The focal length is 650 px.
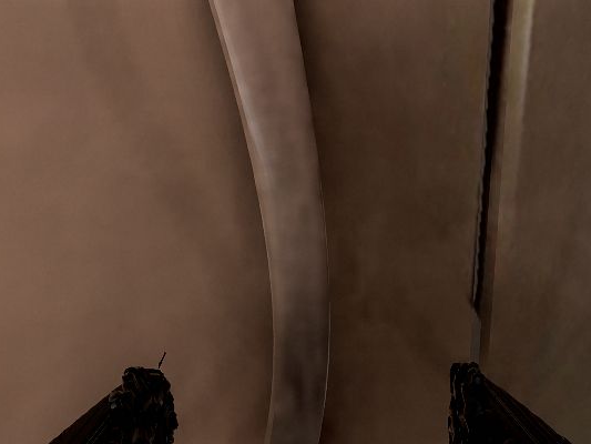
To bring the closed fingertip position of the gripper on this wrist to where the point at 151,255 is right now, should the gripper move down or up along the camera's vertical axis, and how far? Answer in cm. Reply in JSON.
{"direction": "up", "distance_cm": 2.0}

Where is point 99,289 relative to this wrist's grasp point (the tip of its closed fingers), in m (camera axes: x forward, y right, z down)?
(0.032, -0.041, -0.014)

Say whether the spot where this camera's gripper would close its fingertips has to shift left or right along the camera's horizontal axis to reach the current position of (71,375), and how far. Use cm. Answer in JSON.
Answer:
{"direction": "left", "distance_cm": 4.7}

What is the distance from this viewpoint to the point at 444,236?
175mm

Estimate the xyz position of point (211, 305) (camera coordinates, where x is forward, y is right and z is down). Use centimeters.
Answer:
(14.5, -1.9, 1.9)

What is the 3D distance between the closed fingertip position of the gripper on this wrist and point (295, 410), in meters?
0.039

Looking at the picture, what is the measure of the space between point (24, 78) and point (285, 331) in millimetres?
65

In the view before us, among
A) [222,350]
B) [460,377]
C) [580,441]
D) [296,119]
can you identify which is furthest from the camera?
[580,441]

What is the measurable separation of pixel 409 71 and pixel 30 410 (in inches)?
4.35

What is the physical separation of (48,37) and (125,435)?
7.0cm

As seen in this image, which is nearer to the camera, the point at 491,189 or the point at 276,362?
the point at 276,362

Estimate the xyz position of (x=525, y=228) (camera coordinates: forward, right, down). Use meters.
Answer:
(0.191, 0.068, 0.002)

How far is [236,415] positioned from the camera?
15.8 centimetres

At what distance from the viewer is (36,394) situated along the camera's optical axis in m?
0.131

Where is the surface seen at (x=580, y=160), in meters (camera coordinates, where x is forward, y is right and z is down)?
(0.194, 0.086, -0.019)

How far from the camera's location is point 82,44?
11.5cm

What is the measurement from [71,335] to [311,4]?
83 millimetres

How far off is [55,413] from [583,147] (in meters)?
0.160

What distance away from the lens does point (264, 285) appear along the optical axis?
15.0cm

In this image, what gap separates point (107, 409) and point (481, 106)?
0.124m

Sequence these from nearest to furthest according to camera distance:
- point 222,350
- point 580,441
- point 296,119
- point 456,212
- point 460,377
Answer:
point 460,377
point 296,119
point 222,350
point 456,212
point 580,441

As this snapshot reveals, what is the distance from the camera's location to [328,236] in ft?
0.509

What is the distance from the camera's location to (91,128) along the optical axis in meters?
0.120

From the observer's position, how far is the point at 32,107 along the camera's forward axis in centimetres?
11.4

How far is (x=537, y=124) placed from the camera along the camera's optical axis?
18.0 cm

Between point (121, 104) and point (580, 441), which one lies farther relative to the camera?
point (580, 441)

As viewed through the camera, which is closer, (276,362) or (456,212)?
(276,362)
